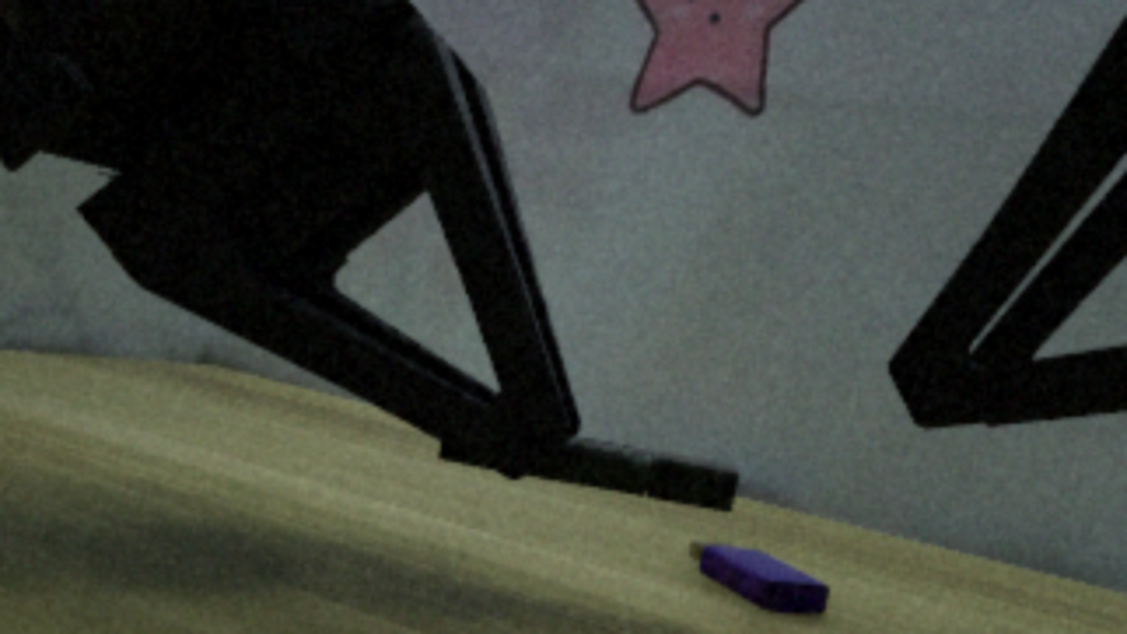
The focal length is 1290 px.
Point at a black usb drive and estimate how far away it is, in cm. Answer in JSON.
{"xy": [607, 457], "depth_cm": 24.9}
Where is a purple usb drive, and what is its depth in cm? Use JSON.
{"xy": [778, 579], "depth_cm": 30.4}
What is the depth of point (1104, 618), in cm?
37.7
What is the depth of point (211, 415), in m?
0.47
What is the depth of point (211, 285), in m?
0.22
